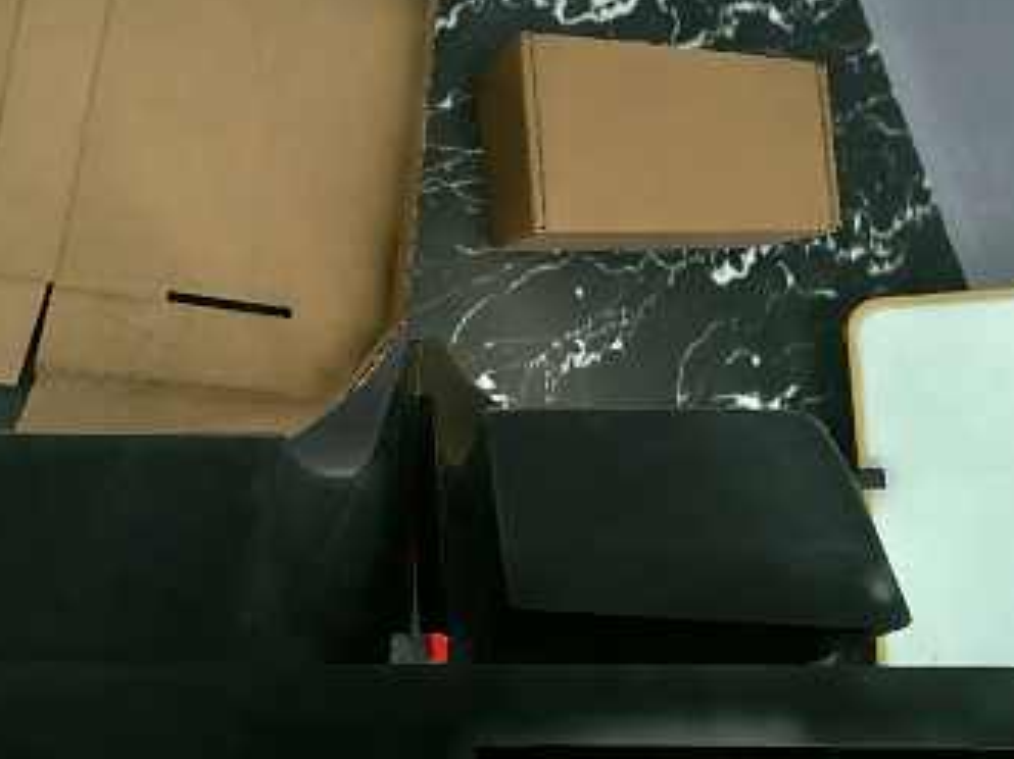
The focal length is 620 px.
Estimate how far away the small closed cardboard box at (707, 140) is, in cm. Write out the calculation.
True span ≈ 19.1 cm
Endpoints: (481, 140), (832, 140)
Span in the image = 832 - 481 = 351 px
Distance from the camera = focal length × true span / span in the image = 620 × 19.1 / 351 = 33.7 cm
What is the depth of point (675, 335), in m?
0.360
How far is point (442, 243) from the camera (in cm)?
32.0
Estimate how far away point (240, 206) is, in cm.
25.2
